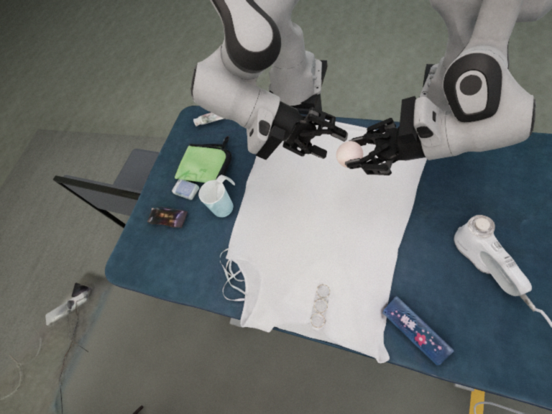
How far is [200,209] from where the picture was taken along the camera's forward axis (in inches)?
41.84

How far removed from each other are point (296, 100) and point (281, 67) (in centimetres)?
13.3

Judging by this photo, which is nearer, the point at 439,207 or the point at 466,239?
the point at 466,239

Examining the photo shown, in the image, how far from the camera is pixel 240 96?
676 millimetres

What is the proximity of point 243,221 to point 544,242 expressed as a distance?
76.9 centimetres

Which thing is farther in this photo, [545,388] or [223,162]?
[223,162]

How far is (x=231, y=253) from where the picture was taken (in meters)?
0.973

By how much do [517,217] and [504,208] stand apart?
34 millimetres

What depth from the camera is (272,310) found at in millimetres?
878

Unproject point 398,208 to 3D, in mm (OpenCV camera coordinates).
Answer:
(335, 5, 938)

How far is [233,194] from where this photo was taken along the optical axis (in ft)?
3.493

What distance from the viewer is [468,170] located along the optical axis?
952 millimetres

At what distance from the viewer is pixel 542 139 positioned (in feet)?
3.123

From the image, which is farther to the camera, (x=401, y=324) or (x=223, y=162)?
(x=223, y=162)

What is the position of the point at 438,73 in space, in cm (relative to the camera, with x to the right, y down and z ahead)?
(46.2, -37.9, 97.5)

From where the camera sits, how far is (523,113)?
1.839ft

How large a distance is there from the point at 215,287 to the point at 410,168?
644mm
